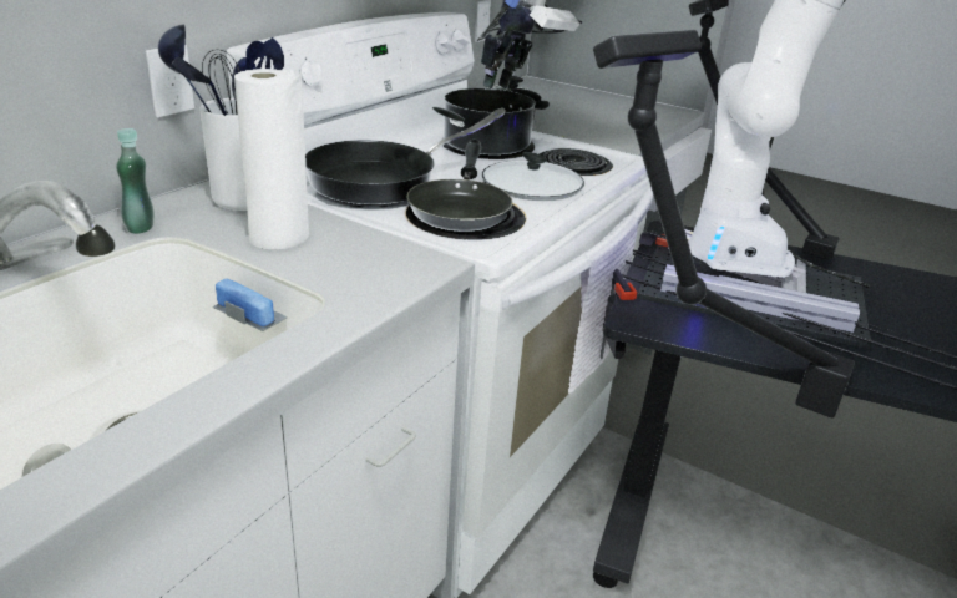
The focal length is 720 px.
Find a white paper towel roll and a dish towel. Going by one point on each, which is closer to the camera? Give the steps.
White paper towel roll: pixel (274, 204), depth ≈ 120.7 cm
Dish towel: pixel (591, 327), depth ≈ 157.6 cm
Compare the depths: 120.7 < 157.6
Closer to the camera: white paper towel roll
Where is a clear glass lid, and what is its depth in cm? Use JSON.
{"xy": [548, 177], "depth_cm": 157.9}
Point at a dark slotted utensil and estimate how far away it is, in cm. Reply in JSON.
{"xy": [258, 49], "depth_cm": 126.4}
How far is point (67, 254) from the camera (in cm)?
119.1
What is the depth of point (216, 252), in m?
1.237
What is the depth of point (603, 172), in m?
1.707
